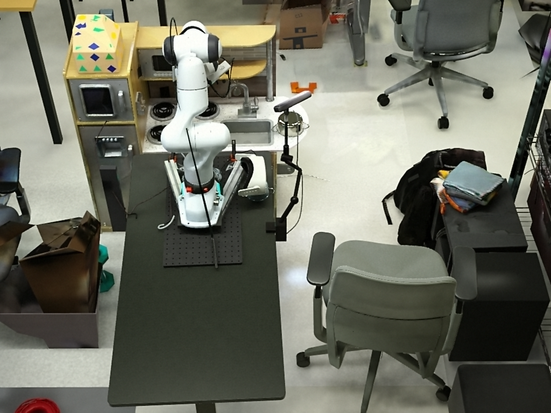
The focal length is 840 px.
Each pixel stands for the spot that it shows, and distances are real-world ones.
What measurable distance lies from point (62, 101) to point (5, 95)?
355mm

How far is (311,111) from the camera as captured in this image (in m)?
4.942

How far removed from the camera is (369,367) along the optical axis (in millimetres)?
3576

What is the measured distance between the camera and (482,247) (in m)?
3.644

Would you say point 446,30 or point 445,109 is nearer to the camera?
point 446,30

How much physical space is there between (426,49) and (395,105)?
1.684 ft

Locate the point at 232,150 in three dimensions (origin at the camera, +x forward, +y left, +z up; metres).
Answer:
(3.654, 0.185, 0.243)

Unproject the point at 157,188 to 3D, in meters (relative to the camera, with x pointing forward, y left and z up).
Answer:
(3.526, 0.493, 0.075)

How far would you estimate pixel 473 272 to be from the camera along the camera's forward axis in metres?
3.139

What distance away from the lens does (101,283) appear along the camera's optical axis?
4040 millimetres

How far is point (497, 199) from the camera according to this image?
3.838 meters

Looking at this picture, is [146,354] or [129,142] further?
[129,142]

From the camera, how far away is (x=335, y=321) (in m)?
3.174

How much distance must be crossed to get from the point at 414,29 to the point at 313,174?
0.941 meters

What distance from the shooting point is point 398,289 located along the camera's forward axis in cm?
280.3

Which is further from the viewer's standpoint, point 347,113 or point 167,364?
point 347,113

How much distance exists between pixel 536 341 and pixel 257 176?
5.043ft
